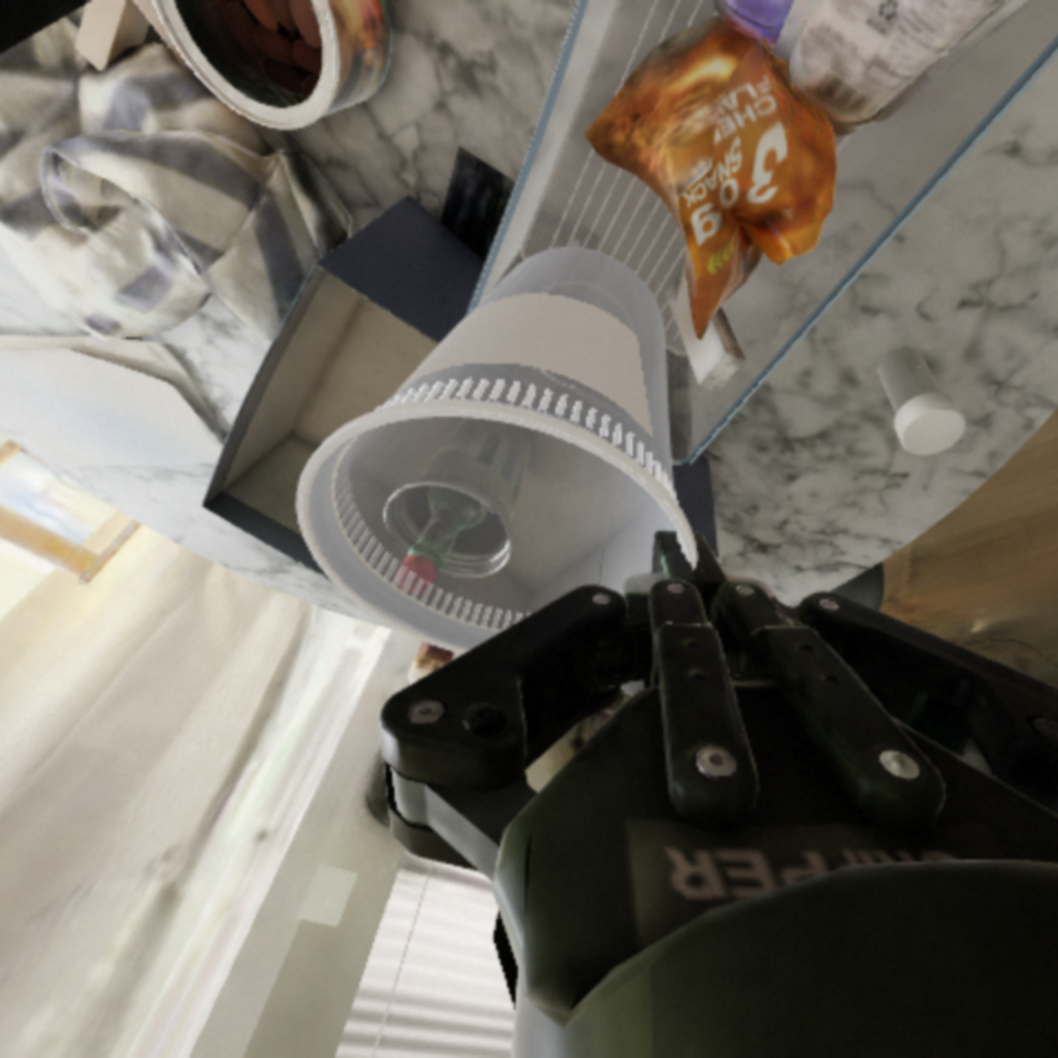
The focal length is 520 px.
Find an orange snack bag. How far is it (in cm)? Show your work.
Position in the image: (735, 199)
Endpoints: (660, 44), (782, 262)
Apparent size = √((782 - 660)² + (262 - 44)²) = 250 px
Real size ≈ 12.7 cm
Depth = focal length · real size / apparent size = 520 · 12.7 / 250 = 26.4 cm
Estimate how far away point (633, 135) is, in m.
0.273
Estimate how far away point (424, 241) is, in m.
0.330
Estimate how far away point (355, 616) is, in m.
0.770
